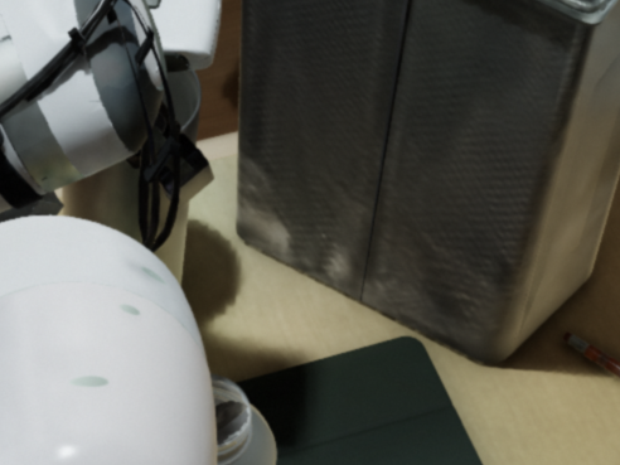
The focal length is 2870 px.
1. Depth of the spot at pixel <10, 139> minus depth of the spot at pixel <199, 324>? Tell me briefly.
About -0.47 meters.
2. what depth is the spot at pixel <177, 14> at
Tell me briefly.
1.40 meters from the camera.
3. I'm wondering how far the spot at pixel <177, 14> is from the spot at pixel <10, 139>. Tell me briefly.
~0.15 meters
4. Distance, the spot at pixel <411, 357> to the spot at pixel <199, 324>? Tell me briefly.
approx 0.13 meters
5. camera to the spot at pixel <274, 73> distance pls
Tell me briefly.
Depth: 1.64 meters.
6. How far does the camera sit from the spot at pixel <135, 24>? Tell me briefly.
Close to 1.31 meters.
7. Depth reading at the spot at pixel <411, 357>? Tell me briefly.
Estimated at 1.74 meters.
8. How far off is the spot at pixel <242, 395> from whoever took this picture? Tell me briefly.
About 1.52 meters.
